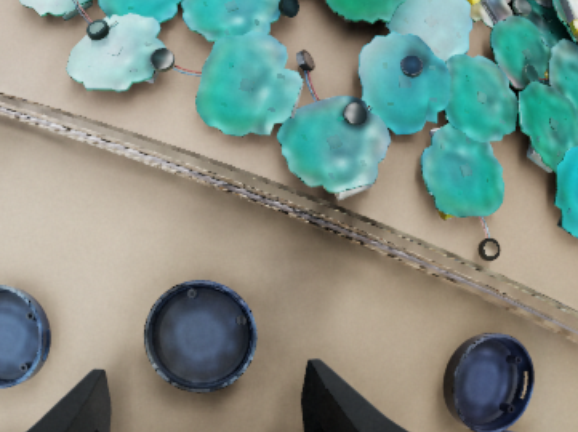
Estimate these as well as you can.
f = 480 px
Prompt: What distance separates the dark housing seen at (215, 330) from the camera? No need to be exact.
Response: 13 centimeters

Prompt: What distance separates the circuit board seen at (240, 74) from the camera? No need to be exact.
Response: 11 centimeters

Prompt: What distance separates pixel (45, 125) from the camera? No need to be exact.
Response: 13 centimeters

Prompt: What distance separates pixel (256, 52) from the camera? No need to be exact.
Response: 11 centimeters

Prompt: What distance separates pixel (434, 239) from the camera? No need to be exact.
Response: 12 centimeters

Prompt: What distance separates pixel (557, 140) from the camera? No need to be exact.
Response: 12 centimeters

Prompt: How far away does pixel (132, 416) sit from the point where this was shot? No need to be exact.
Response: 12 centimeters

